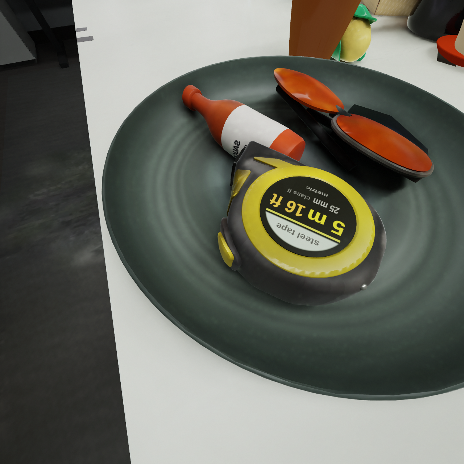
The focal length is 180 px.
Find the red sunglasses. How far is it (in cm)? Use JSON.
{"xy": [410, 155], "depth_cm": 11.5}
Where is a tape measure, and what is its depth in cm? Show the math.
Pixel: (327, 235)
Opposite edges: (228, 204), (379, 267)
Size in the image = sqrt((379 - 228)**2 + (267 - 204)**2) = 164 px
True size ~ 6.5 cm
Depth = focal length * true size / size in the image = 180 * 6.5 / 164 = 7.1 cm
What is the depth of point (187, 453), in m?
0.079
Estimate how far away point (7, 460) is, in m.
0.596
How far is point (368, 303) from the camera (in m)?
0.098
